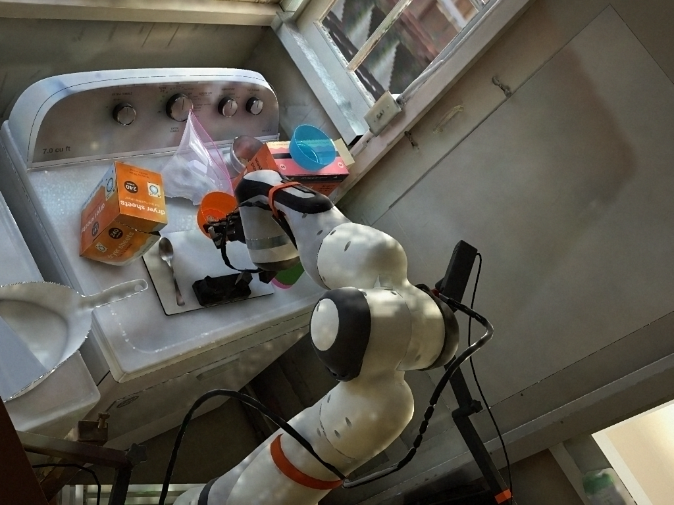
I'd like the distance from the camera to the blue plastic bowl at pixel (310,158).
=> About 5.6 ft.
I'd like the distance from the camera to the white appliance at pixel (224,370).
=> About 5.9 ft.
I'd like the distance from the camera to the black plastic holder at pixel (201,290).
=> About 5.1 ft.
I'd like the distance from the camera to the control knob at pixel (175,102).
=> About 5.4 ft.
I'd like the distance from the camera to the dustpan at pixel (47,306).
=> About 4.4 ft.
